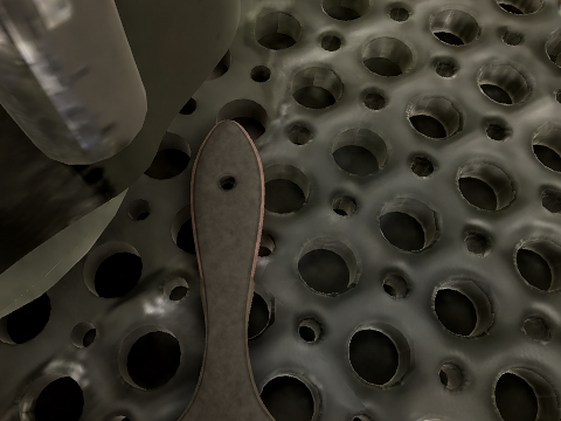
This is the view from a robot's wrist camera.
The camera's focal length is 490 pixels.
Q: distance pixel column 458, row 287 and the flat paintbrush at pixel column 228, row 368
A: 0.099 m
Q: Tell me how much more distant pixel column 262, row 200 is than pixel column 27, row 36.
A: 0.146 m
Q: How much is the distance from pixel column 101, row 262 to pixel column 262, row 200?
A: 0.074 m
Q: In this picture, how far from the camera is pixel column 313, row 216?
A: 0.201 m
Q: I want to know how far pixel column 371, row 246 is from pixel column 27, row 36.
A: 0.163 m
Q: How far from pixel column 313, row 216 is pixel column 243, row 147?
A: 0.041 m
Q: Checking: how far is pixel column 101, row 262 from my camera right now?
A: 0.205 m
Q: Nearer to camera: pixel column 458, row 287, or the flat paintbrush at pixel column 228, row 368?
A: the flat paintbrush at pixel column 228, row 368
